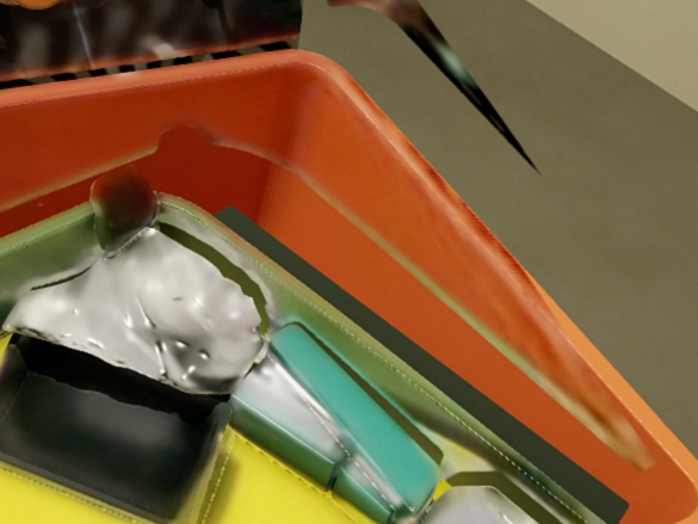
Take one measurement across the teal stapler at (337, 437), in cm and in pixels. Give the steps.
True span ≈ 4.6 cm
Endpoints: (303, 478), (372, 399)
Apparent span = √((372 - 303)² + (478 - 399)²) = 105 px
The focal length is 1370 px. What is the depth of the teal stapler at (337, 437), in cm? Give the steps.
Depth = focal length · true span / apparent span = 1370 · 4.6 / 105 = 60.0 cm
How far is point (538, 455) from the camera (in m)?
0.657
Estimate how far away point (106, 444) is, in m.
0.583
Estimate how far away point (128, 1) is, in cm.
90.9
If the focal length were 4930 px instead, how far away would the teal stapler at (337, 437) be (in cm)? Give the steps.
Depth = focal length · true span / apparent span = 4930 · 4.6 / 105 = 216.0 cm
